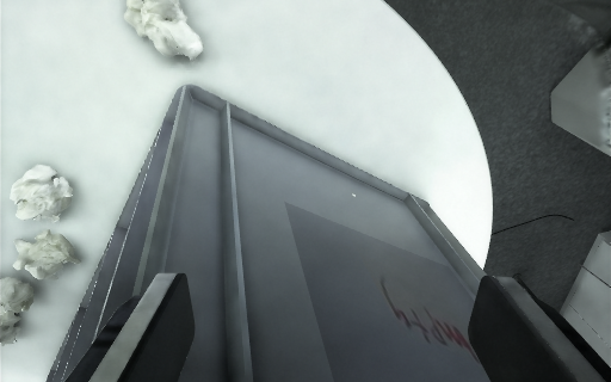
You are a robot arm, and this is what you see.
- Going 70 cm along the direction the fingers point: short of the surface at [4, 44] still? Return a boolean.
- False
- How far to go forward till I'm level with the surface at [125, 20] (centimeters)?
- 29.2 cm
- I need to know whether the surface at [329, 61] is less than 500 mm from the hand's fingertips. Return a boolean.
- True
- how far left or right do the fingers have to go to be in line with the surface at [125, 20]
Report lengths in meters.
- Left: 0.176 m
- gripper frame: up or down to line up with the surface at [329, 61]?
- Up
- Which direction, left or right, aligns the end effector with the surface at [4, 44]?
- Left
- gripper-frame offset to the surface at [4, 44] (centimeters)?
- Left: 28.9 cm / up: 5.8 cm / forward: 28.2 cm
